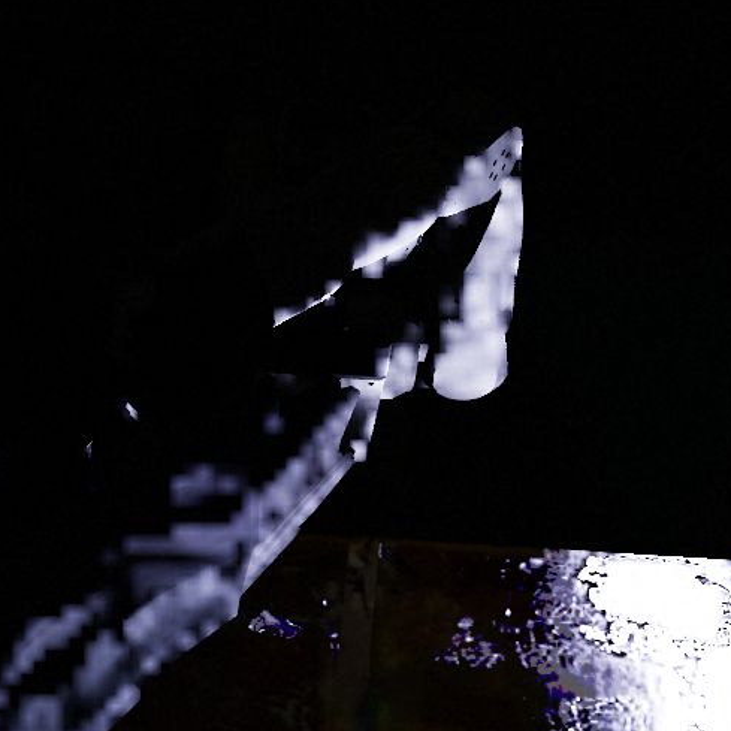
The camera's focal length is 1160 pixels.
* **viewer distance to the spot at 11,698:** 0.89 meters
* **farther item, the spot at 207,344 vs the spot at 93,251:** The spot at 93,251
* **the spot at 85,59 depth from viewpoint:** 2.29 meters
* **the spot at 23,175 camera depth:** 2.11 meters
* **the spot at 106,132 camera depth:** 2.16 meters
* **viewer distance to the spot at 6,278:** 2.15 meters
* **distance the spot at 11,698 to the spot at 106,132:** 1.46 meters
